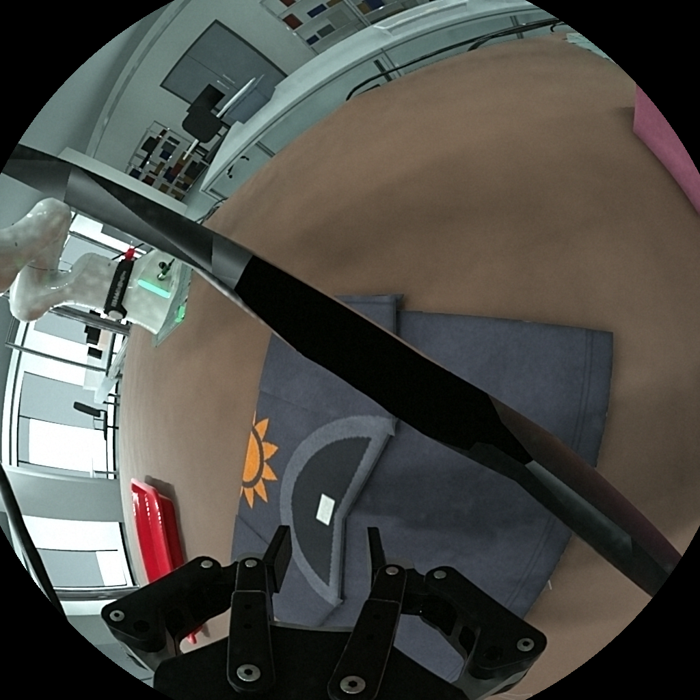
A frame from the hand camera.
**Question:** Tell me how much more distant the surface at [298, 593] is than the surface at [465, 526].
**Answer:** 3.9 cm

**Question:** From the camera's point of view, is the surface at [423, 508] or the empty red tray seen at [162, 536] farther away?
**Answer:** The empty red tray seen at [162, 536]

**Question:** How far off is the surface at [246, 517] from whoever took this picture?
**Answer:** 22.1 cm

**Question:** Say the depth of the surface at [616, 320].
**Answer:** 10.2 cm

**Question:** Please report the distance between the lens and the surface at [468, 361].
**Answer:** 14.9 cm

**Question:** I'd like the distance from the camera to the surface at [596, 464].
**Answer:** 9.2 cm

